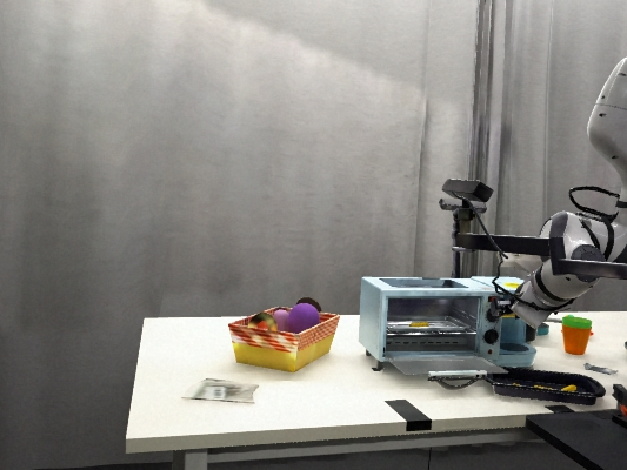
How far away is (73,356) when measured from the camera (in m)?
2.307

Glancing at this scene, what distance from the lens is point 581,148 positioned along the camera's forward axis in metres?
2.741

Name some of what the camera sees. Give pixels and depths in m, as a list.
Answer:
- clear plastic packet (217, 387): 1.272 m
- checkered basket (317, 337): 1.476 m
- black baking tray (586, 390): 1.348 m
- orange cup (574, 336): 1.649 m

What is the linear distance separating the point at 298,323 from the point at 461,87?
1465 mm

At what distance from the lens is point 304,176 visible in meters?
2.483

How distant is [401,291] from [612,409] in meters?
0.508

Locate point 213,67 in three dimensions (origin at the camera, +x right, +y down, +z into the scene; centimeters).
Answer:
(-39.4, -66.1, 234.9)

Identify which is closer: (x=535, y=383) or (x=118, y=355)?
(x=535, y=383)

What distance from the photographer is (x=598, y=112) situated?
1.139 metres

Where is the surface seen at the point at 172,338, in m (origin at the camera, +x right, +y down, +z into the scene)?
(-0.392, 0.289, 1.655)

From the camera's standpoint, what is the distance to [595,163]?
274.6 cm

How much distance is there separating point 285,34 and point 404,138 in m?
0.658

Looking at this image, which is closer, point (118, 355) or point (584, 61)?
point (118, 355)

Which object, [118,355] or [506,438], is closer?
[506,438]

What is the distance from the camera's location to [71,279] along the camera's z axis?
228.0cm

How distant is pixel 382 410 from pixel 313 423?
0.524ft

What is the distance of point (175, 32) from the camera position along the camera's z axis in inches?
90.11

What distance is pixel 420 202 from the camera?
2.589 metres
